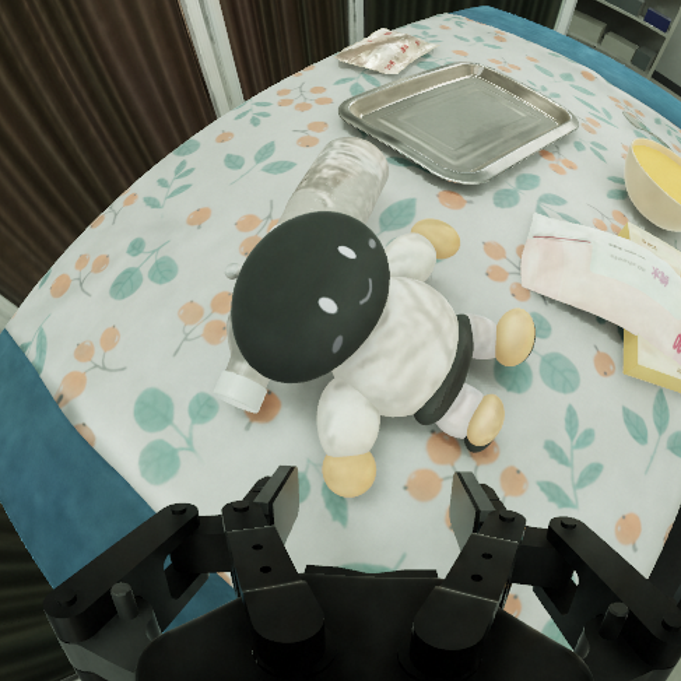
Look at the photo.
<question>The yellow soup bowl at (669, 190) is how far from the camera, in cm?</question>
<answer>Close to 27.3cm.</answer>
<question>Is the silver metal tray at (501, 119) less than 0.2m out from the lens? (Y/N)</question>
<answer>N</answer>
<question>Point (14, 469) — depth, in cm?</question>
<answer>About 23.9cm.</answer>
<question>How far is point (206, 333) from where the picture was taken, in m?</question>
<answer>0.275m.</answer>
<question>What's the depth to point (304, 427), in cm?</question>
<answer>23.9cm, roughly.</answer>
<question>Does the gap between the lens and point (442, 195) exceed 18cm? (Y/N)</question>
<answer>Y</answer>
